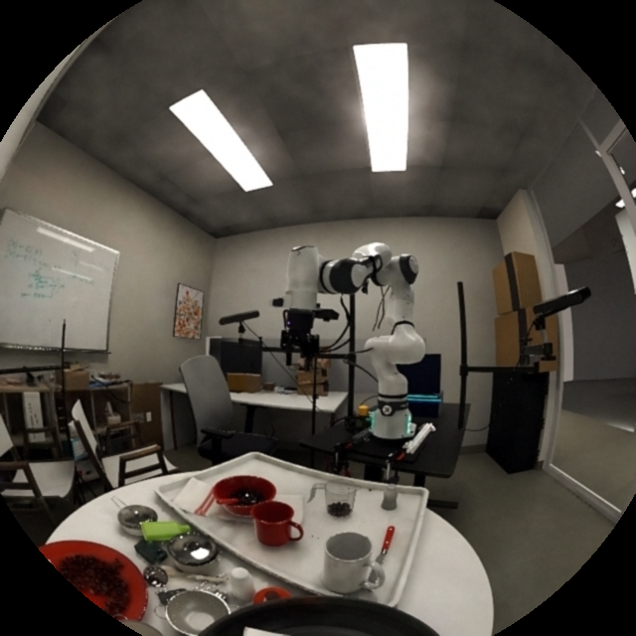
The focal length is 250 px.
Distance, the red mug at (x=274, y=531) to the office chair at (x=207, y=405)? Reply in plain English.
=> Around 1501 mm.
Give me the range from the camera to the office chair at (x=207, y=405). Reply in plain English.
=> About 1654 mm.
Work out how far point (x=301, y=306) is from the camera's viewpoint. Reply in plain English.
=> Looks like 649 mm.
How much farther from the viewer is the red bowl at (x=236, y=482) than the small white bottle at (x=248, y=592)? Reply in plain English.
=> Roughly 359 mm farther from the camera.
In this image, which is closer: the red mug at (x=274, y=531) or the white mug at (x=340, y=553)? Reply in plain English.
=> Pretty sure it's the white mug.
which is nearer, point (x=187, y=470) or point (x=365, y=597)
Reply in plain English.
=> Point (x=365, y=597), it seems.
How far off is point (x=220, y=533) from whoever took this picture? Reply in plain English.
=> About 381 mm.
